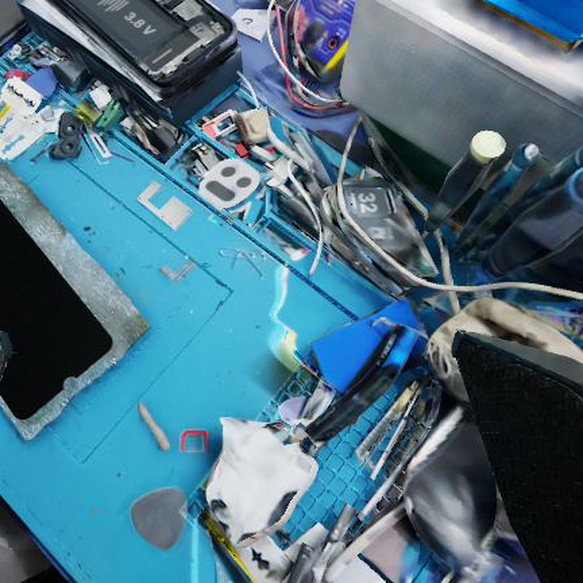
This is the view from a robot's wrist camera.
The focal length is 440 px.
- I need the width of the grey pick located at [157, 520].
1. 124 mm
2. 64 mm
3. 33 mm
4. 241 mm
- 3
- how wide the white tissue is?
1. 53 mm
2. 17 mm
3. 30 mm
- 1
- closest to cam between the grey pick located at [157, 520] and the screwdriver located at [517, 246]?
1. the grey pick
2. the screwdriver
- 2
